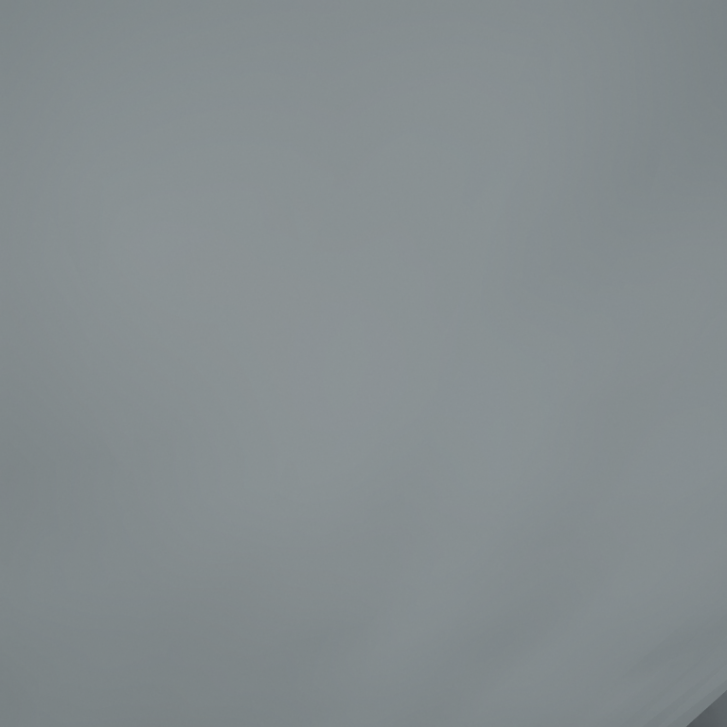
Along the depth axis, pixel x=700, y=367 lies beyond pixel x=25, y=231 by 15.4 cm.
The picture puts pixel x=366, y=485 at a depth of 30.8 cm.
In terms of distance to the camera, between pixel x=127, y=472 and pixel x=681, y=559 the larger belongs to pixel x=681, y=559.
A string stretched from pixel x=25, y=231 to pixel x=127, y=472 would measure 9.7 cm.
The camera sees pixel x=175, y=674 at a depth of 37.6 cm.
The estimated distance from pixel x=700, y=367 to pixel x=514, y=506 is 9.9 cm.
